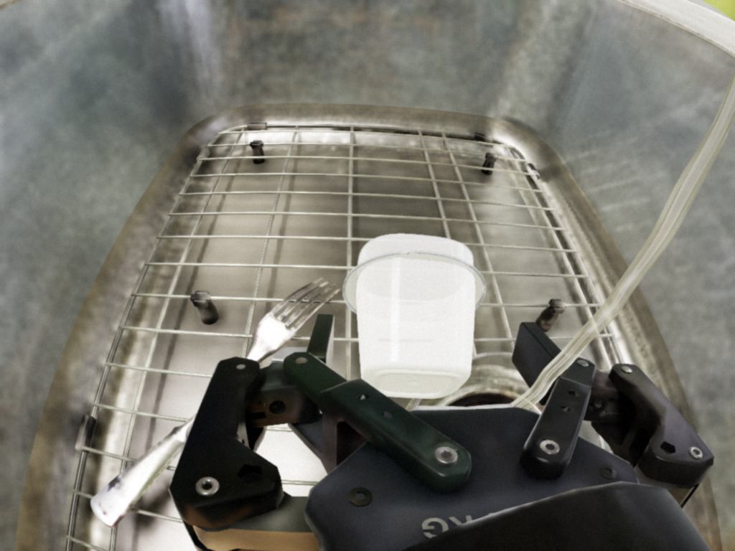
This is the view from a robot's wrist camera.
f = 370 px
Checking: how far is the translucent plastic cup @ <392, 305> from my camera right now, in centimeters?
15.7 cm
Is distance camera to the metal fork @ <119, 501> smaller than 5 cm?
No
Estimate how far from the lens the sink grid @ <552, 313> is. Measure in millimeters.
230 mm
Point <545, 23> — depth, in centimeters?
28.6 cm
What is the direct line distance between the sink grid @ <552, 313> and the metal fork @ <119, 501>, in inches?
11.0 in
